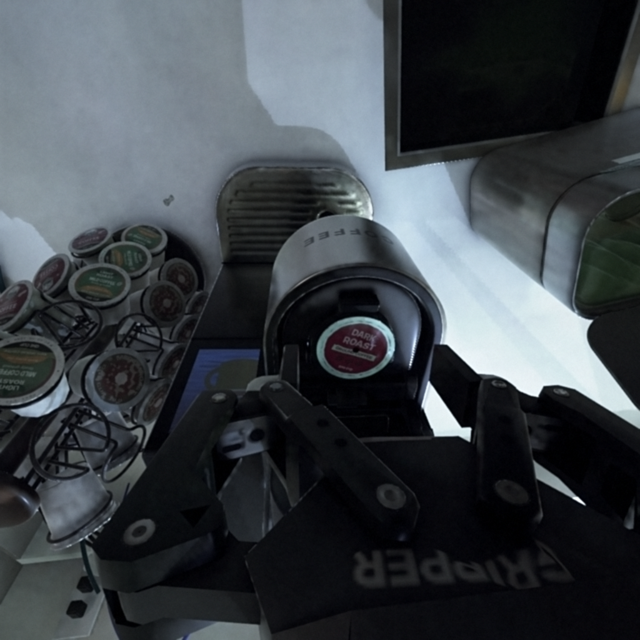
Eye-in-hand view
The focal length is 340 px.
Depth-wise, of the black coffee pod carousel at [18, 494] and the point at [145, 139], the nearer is the black coffee pod carousel at [18, 494].
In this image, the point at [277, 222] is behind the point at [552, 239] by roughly 12.1 centimetres.
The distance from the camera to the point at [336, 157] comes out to 42.9 centimetres.
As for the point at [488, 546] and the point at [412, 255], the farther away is the point at [412, 255].
